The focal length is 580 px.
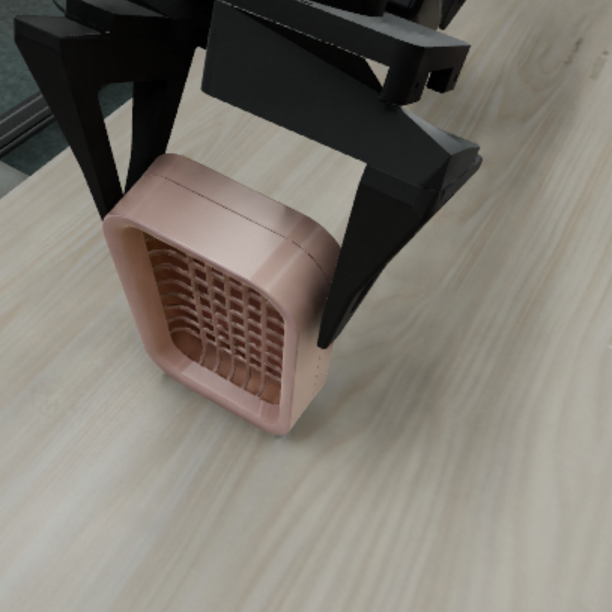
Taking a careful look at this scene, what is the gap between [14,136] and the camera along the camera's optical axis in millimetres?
1316

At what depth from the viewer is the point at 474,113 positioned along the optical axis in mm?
462

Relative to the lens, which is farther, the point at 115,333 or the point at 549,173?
the point at 549,173

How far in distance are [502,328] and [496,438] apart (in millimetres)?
72

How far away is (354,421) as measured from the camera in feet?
0.96

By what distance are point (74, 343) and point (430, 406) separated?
192 mm

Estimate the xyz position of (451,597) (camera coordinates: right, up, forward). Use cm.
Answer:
(6.5, -12.9, 24.2)

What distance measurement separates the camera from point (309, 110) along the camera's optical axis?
151 millimetres

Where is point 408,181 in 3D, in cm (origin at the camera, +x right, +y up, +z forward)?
(2.5, 3.0, 14.4)

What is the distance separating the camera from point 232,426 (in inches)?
11.23

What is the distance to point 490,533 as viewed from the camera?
26.1 centimetres

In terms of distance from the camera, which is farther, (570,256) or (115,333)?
(570,256)

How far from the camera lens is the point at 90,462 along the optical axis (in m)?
0.27

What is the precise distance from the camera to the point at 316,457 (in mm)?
278

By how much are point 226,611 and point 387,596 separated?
70 millimetres

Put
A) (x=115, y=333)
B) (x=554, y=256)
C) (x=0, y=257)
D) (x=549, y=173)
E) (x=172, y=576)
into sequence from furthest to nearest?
(x=549, y=173), (x=554, y=256), (x=0, y=257), (x=115, y=333), (x=172, y=576)

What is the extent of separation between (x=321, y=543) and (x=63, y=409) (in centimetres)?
14.2
